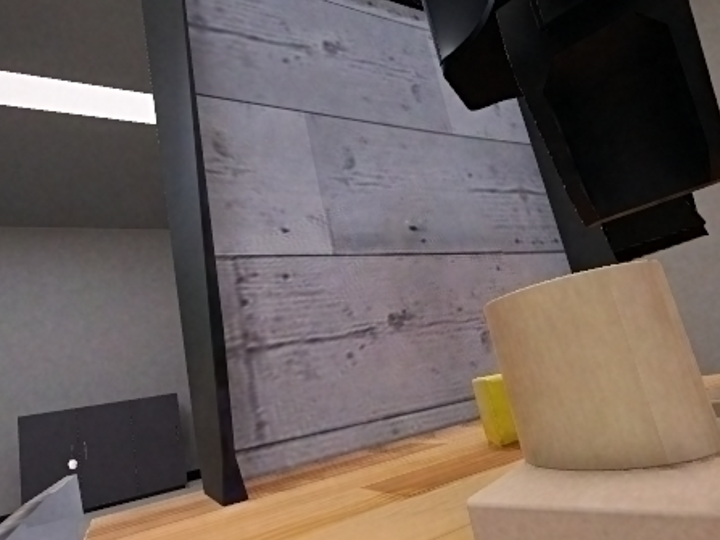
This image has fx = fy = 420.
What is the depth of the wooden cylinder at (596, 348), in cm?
6.2
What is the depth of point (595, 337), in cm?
6.5
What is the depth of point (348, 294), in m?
0.271
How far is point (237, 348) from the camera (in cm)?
23.0
